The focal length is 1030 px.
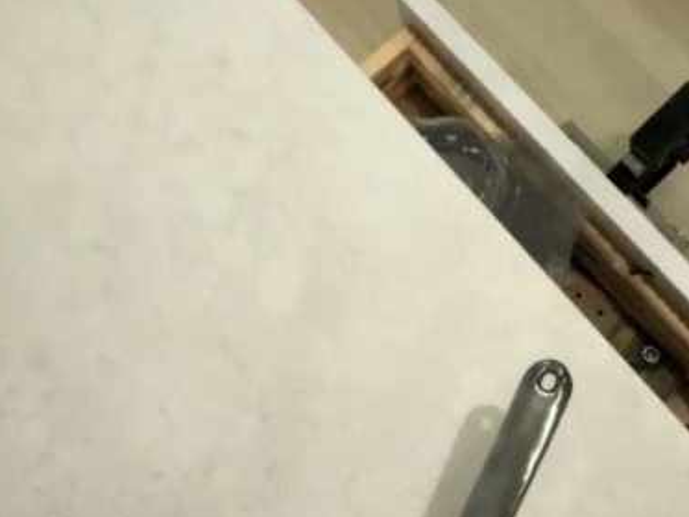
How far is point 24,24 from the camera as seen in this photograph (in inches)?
29.87

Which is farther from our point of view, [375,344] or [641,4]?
[641,4]

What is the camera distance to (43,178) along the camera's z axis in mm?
730

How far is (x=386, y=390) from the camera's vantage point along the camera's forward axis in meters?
0.66

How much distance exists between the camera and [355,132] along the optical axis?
69.8 cm

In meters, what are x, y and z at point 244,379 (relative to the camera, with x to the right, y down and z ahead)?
(-0.065, 0.079, 0.675)

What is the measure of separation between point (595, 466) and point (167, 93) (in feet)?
1.26

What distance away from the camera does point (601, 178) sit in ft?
2.42

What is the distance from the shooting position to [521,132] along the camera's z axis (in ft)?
2.52

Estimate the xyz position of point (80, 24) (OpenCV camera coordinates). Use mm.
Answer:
(-193, -171, 751)

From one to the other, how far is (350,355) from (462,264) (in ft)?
0.31

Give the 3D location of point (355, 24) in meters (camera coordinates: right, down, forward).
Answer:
(0.019, -0.400, 1.748)

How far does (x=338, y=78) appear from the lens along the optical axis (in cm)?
70.8

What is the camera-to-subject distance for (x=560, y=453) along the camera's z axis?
0.63 m

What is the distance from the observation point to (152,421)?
0.68 metres

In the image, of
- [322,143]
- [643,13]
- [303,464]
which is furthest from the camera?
[643,13]

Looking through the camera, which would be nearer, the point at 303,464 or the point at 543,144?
the point at 303,464

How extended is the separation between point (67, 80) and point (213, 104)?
0.11m

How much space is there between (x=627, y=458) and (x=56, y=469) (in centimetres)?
36.6

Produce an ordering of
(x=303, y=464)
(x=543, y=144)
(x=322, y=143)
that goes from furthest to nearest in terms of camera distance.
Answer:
(x=543, y=144) > (x=322, y=143) > (x=303, y=464)

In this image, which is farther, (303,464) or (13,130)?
(13,130)

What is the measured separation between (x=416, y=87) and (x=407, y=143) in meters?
0.21

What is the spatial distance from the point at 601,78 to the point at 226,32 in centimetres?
106.1
